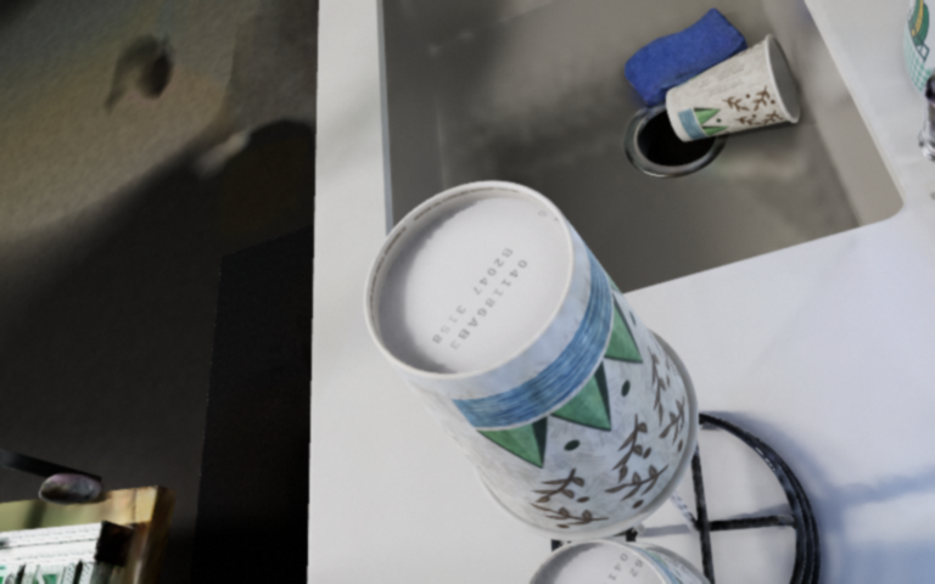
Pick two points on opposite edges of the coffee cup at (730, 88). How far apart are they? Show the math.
True span ≈ 13.3 cm
Edge pixels: (666, 101), (792, 76)
Span in pixels = √((792 − 666)² + (101 − 76)²) = 128 px
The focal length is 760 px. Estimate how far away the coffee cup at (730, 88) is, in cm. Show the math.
Distance = focal length × true span / span in pixels = 760 × 13.3 / 128 = 79.0 cm
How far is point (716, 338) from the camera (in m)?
0.541
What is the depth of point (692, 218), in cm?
78.8
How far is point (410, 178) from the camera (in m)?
0.834
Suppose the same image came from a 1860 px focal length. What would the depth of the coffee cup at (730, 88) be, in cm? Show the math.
Distance = focal length × true span / span in pixels = 1860 × 13.3 / 128 = 193.3 cm
